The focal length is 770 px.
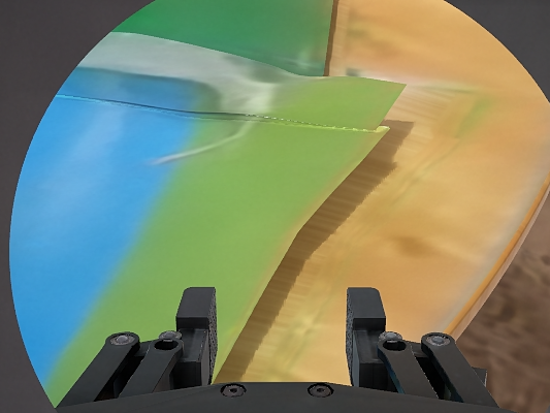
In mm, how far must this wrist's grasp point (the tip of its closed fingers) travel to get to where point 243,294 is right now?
157

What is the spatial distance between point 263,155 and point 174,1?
0.155 meters

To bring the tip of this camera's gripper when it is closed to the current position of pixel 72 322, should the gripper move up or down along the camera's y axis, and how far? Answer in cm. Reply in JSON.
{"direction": "down", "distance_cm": 2.3}

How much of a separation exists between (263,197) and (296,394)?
247mm

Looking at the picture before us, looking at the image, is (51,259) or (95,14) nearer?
(95,14)

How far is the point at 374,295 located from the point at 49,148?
0.892 ft

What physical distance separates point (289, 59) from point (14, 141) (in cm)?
45.1

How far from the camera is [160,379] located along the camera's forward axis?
0.504 ft

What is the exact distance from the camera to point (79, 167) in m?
0.403

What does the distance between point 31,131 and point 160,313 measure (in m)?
0.339

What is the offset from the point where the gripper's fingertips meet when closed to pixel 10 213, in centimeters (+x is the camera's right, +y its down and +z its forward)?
(-0.7, -3.0, -17.8)

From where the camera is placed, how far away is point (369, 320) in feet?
0.586

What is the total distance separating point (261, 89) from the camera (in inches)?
16.63

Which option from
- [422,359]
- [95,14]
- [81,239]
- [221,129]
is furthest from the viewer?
[221,129]

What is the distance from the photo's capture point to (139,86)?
16.80 inches

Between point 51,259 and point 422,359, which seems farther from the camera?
point 51,259

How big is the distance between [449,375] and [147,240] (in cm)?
24.3

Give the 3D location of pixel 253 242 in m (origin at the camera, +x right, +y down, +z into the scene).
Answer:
(-0.010, 0.017, 0.370)

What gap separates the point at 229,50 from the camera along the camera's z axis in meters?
0.466

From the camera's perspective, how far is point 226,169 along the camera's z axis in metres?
0.396

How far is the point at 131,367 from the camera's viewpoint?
16.9cm

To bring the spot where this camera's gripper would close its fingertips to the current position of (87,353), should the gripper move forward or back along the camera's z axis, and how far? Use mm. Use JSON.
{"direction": "forward", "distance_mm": 144}

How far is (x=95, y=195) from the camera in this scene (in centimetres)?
39.3

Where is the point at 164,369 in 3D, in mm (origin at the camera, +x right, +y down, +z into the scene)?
(-22, 33, 157)

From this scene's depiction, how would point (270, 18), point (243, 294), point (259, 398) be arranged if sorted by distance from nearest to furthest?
point (259, 398), point (243, 294), point (270, 18)

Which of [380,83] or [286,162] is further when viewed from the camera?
[380,83]

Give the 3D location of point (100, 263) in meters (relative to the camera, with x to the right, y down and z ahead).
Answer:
(-0.083, 0.027, 0.370)
